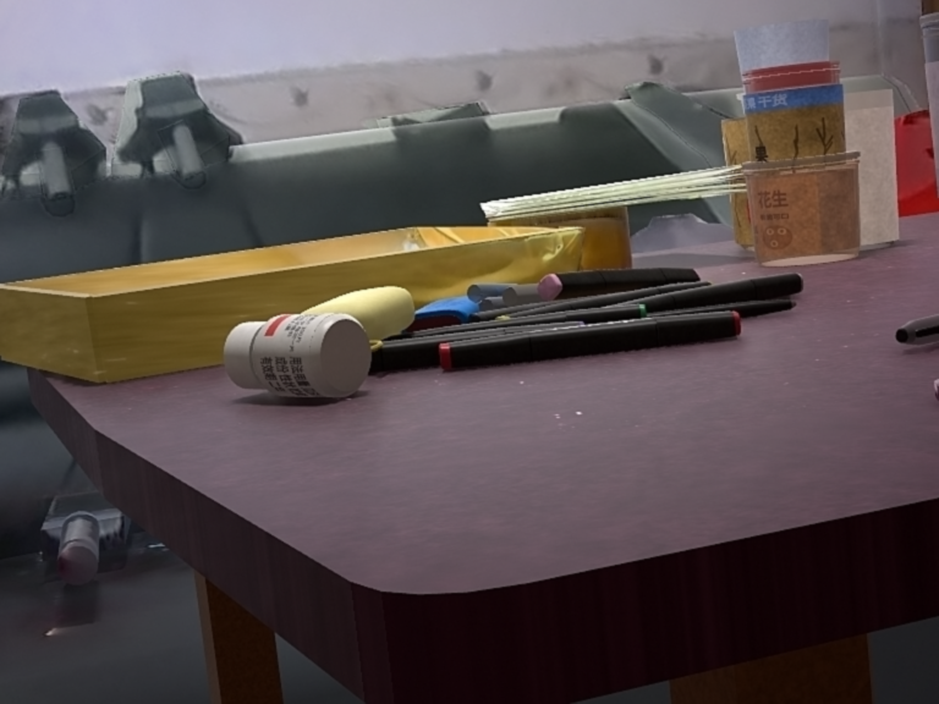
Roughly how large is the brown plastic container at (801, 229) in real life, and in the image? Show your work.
True span ≈ 7.3 cm
Edge pixels: (750, 216), (859, 204)
Span in pixels = √((859 − 750)² + (216 − 204)²) = 110 px
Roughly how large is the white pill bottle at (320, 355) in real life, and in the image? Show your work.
True span ≈ 5.2 cm
Edge pixels: (251, 355), (371, 355)
Span in pixels = 371 − 251 = 120 px
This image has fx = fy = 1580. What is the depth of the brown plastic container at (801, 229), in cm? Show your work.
Depth = focal length × true span / span in pixels = 1580 × 7.3 / 110 = 104.9 cm
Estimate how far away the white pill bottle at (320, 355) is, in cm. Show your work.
Depth = focal length × true span / span in pixels = 1580 × 5.2 / 120 = 68.5 cm
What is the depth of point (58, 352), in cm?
88.8
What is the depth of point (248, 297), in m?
0.859
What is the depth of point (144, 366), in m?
0.837
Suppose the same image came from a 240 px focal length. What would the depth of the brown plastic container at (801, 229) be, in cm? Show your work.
Depth = focal length × true span / span in pixels = 240 × 7.3 / 110 = 15.9 cm
